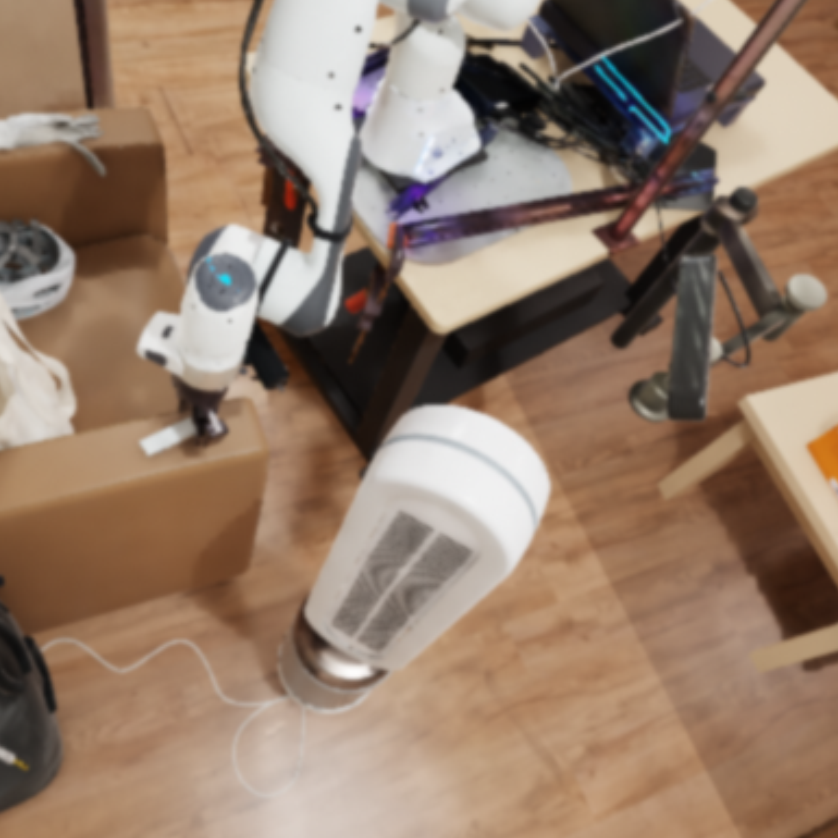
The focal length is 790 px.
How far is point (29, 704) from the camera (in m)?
1.361
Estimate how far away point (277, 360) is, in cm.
106.7
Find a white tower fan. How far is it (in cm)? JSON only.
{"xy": [442, 506], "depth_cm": 85.5}
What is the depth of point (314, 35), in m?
0.773
